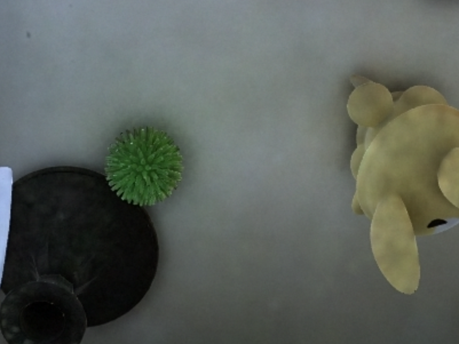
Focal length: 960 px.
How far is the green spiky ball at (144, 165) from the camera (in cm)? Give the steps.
Physical size ≈ 3.7 cm
Opposite edges: (106, 165), (181, 165)
Apparent size = 181 - 106 = 75 px
Depth = focal length * physical size / apparent size = 960 * 3.7 / 75 = 47.4 cm
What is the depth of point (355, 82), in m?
0.475
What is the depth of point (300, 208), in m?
0.513
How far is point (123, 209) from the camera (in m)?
0.510
